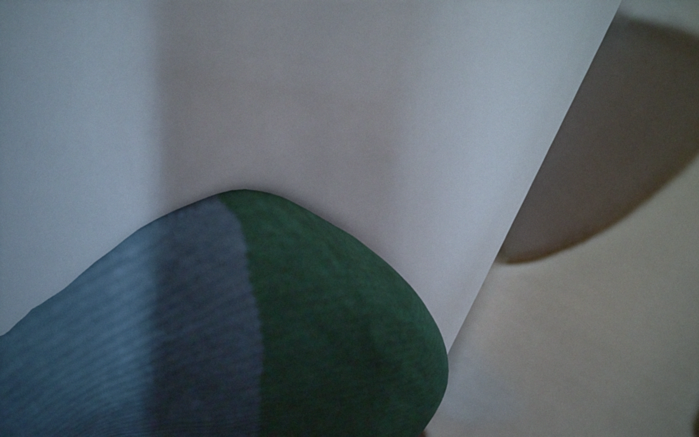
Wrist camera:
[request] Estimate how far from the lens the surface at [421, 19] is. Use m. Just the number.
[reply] 0.090
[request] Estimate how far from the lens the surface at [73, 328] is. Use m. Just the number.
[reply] 0.075
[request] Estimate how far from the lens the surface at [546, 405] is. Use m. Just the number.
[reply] 0.232
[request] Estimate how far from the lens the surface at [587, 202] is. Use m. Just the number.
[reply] 0.198
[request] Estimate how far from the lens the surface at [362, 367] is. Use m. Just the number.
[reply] 0.094
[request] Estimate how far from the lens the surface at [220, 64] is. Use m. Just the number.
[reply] 0.070
